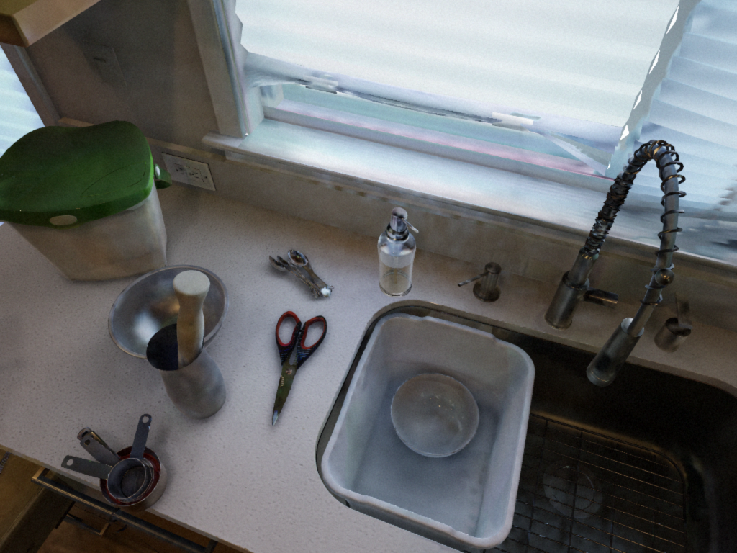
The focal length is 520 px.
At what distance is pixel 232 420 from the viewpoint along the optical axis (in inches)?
33.15

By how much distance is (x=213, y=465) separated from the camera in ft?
2.609

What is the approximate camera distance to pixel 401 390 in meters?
1.048

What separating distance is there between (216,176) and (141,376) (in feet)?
1.518

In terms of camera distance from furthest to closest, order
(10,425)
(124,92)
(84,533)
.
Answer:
(84,533) → (124,92) → (10,425)

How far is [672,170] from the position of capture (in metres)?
0.562

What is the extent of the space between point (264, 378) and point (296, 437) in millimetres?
122

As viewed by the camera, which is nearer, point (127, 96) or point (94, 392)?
point (94, 392)

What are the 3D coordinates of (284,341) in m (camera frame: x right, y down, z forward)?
(-0.150, 0.116, 0.938)

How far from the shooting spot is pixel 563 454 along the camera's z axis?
3.395 ft

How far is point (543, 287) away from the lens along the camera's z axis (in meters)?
1.017

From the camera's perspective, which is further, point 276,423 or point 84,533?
point 84,533

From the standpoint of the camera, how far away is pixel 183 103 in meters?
1.041

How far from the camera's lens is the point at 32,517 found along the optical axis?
0.979m

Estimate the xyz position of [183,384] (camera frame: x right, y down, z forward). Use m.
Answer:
(-0.268, 0.155, 0.758)

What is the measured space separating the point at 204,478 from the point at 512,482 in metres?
0.469

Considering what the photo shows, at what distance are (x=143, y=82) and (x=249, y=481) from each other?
0.782 m
